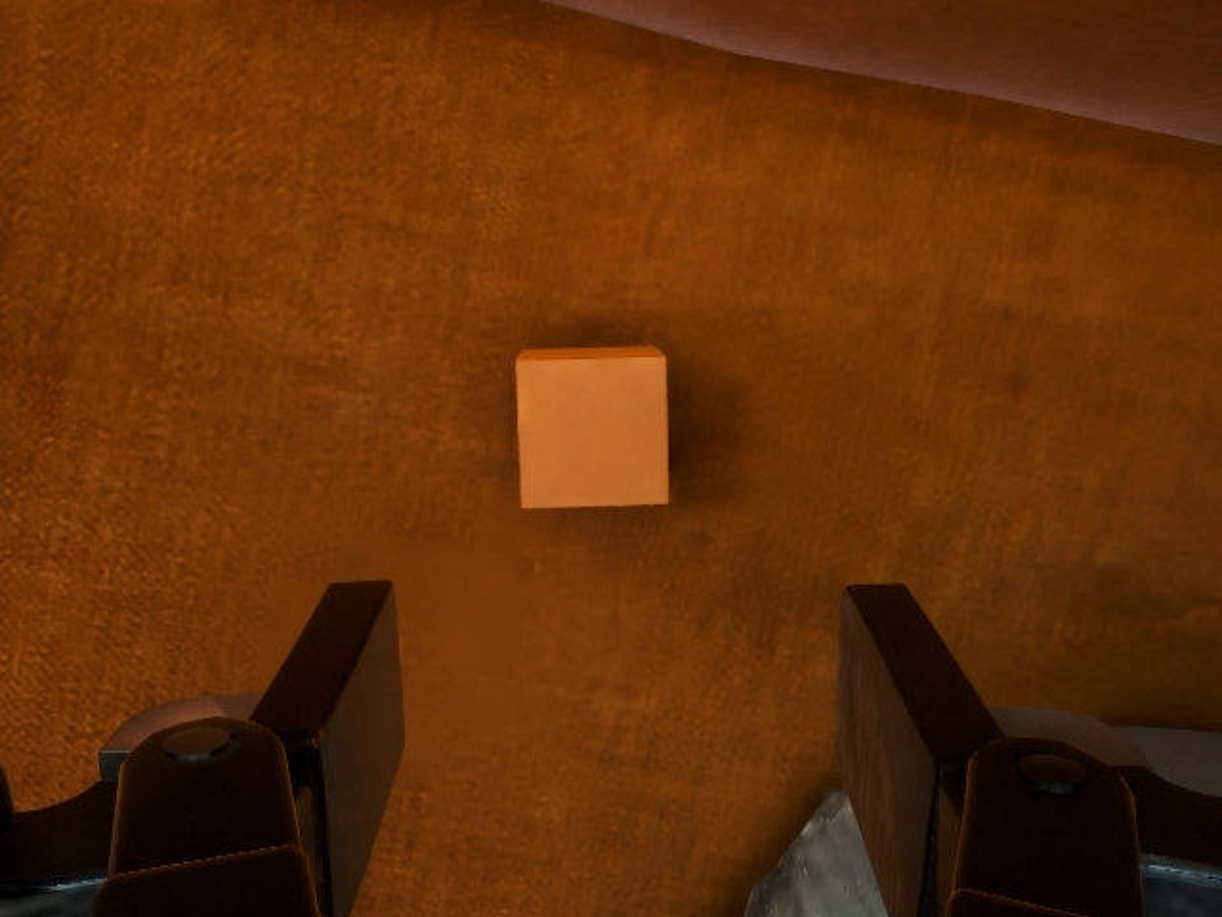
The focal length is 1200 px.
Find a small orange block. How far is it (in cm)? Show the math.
Location: (594, 453)
Endpoints: (590, 348), (595, 506)
Size in the image = √((595 - 590)² + (506 - 348)²) = 158 px
Actual size ≈ 2.9 cm
Depth = focal length · actual size / size in the image = 1200 · 2.9 / 158 = 22.0 cm
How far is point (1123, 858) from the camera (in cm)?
8.0
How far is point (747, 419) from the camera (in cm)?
22.8
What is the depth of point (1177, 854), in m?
0.086
